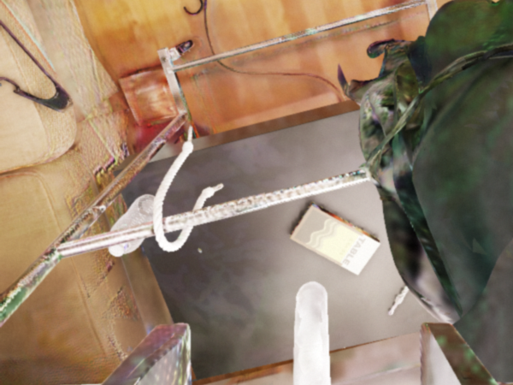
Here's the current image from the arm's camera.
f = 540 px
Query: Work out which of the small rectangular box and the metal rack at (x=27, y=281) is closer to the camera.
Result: metal rack
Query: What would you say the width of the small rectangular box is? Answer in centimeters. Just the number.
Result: 9.5
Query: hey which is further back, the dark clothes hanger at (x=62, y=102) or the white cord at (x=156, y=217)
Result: dark clothes hanger
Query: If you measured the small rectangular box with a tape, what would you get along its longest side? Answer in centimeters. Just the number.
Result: 17.9
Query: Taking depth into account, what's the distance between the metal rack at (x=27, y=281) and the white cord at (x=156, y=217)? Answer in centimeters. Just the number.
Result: 16.7
